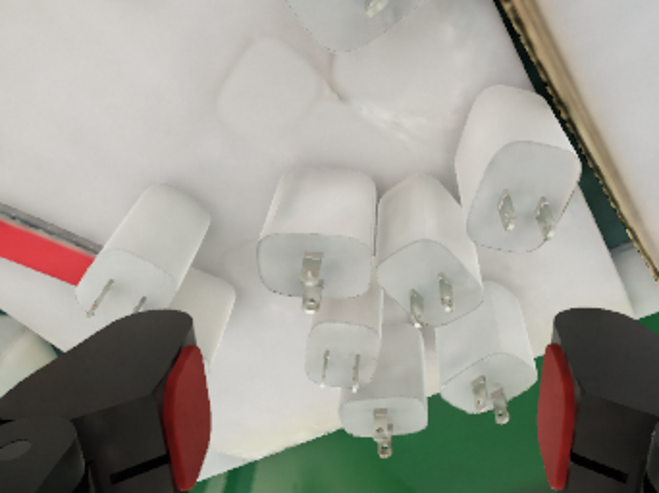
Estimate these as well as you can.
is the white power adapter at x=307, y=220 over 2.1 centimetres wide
yes

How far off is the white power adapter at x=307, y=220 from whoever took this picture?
18.3 centimetres

